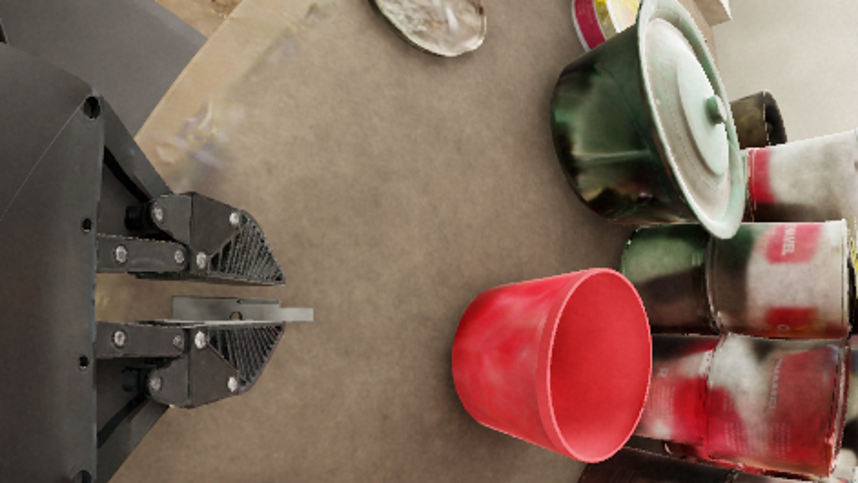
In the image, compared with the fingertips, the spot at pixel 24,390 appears lower.
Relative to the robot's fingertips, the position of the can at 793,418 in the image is lower.
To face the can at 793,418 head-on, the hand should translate 0.318 m to the right and 0.076 m down.
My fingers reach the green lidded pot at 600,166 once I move 0.184 m to the right, 0.110 m up and 0.161 m forward.
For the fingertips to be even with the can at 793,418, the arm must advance 0.107 m.
